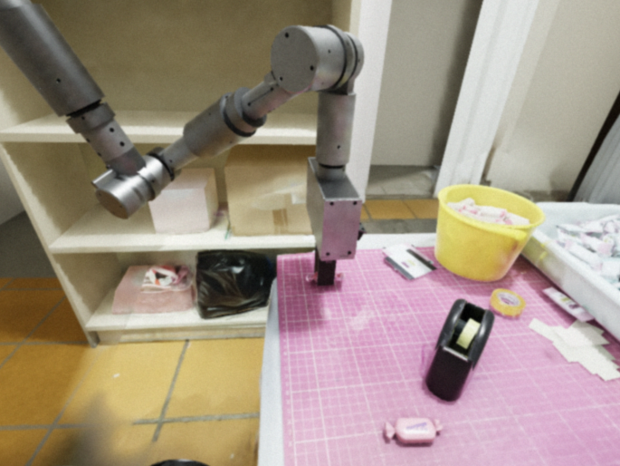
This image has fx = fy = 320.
Depth-wise, of the black tape dispenser @ (443, 378) and the pink bag @ (146, 290), the nearer is the black tape dispenser.
From the viewpoint of this photo, the black plastic bag @ (215, 274) is 112.9 cm away.
Measured point to point, the black plastic bag @ (215, 274) and the yellow bucket @ (462, 249) are 86.2 cm apart.
The yellow bucket @ (462, 249) appears at a camera distance of 50.1 cm.
Looking through the camera, the pink wrapped candy @ (416, 429) is about 31.1 cm away.
Looking at the point at (245, 203) and the point at (93, 122), what sits nearer the lens is the point at (93, 122).
Measured from the camera, the point at (291, 313) is 45.1 cm away.
